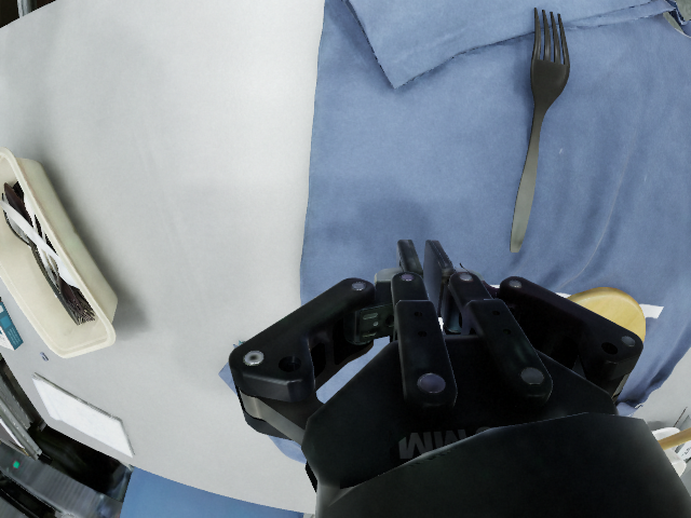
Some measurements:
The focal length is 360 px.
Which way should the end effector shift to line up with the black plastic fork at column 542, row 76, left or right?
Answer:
right
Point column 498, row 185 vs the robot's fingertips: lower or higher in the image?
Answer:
higher
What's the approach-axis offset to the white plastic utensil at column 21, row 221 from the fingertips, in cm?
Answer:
8.3 cm
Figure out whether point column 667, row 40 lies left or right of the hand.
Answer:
right
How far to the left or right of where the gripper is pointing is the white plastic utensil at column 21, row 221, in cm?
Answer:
left: 37.3 cm
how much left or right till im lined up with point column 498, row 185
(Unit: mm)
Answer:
right: 69 mm
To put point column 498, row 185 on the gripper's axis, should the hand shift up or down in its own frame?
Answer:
up
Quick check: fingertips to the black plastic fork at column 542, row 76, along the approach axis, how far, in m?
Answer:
0.050 m
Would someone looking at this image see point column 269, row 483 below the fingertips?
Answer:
yes
